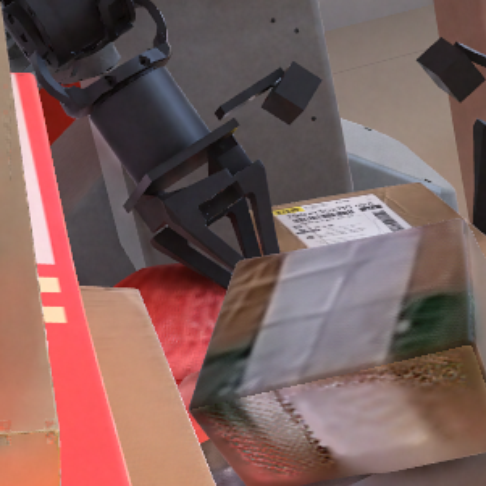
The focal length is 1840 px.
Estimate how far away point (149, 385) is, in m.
0.75
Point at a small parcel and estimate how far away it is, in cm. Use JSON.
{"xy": [326, 404], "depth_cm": 87.1}
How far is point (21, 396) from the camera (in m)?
0.35
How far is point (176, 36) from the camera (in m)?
1.44
